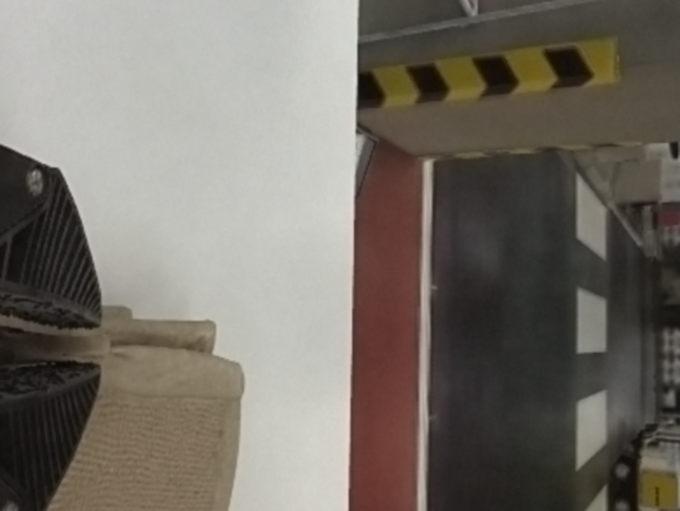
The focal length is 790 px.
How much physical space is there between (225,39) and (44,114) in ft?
0.419

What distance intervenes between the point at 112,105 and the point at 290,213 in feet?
0.475

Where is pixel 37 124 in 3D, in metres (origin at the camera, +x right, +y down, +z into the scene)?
(-0.107, -0.046, 0.282)

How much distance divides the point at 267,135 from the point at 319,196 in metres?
0.065

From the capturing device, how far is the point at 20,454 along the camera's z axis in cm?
14.9

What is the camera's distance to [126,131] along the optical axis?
1.060 ft

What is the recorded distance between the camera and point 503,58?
6.677 feet

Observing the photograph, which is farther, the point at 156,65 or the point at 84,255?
the point at 156,65

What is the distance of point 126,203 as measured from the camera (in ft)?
1.056

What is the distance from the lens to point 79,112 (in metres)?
0.300

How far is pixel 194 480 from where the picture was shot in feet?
0.917

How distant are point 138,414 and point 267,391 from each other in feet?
0.580

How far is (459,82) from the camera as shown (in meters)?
2.082

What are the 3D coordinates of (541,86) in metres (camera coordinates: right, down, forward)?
(0.524, -0.440, 2.038)

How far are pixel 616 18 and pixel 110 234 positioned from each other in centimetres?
188.5

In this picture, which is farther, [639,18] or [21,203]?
[639,18]

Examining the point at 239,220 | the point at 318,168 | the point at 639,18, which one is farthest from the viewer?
the point at 639,18

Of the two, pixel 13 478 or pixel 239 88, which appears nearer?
pixel 13 478

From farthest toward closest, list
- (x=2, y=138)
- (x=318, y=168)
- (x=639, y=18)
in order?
(x=639, y=18) > (x=318, y=168) > (x=2, y=138)

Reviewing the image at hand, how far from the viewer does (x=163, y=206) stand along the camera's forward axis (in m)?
0.343

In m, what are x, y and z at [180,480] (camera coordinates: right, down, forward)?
(-0.055, 0.078, 0.272)

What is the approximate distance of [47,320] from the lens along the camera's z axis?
0.189 m

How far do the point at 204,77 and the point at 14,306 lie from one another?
0.223 m
